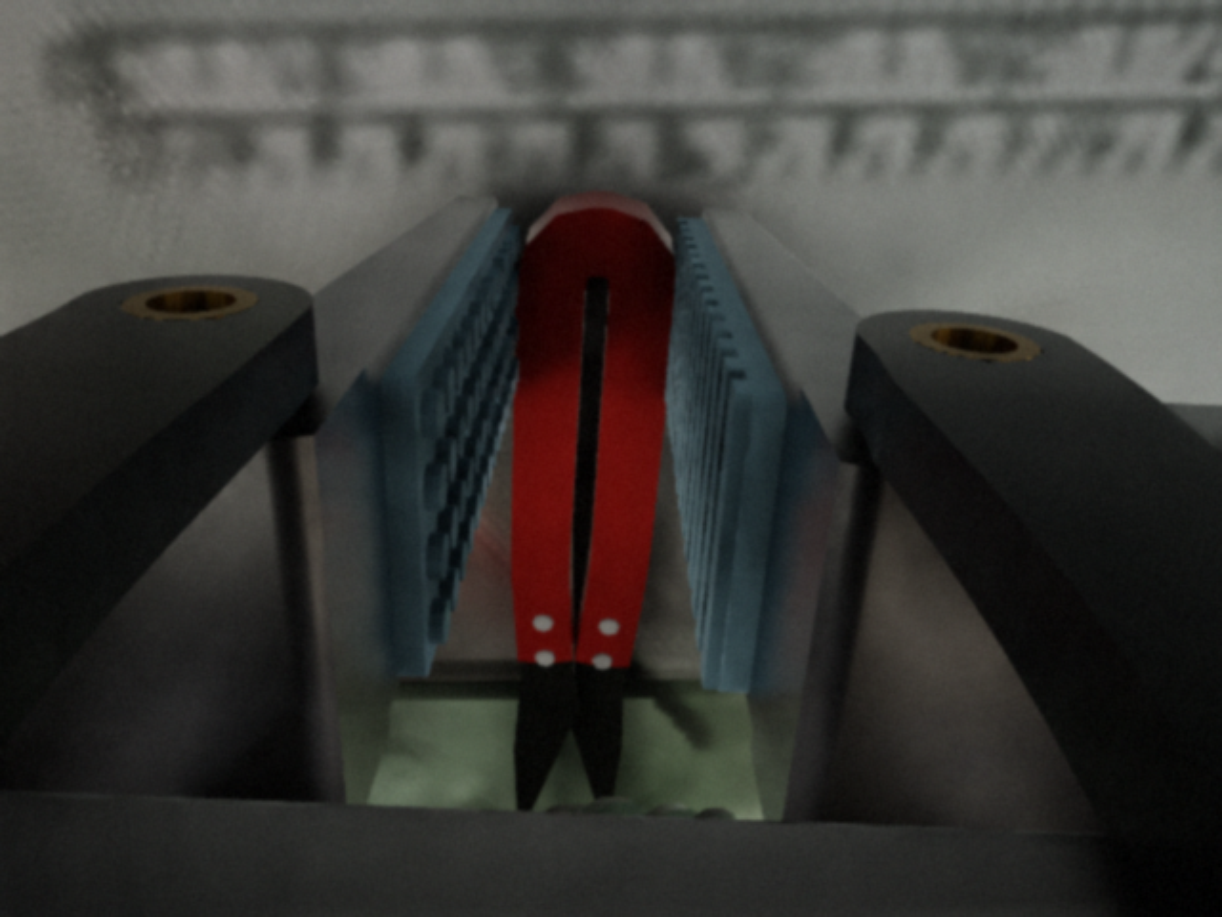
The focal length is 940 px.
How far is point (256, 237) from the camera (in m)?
0.12
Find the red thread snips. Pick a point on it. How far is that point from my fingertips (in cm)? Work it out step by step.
Where the fingertips would meet: at (595, 309), depth ~ 11.2 cm
Red thread snips: at (573, 686), depth ~ 14.4 cm
Ahead = object depth - fingertip depth = 14.4 - 11.2 = 3.2 cm
Right of the fingertips ~ -0.4 cm
Down from the fingertips ~ 5.2 cm
Total distance = sqrt(ahead**2 + right**2 + down**2) = sqrt(3.2**2 + (-0.4)**2 + 5.2**2) = 6.1 cm
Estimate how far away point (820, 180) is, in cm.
11.2
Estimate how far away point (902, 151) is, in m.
0.11
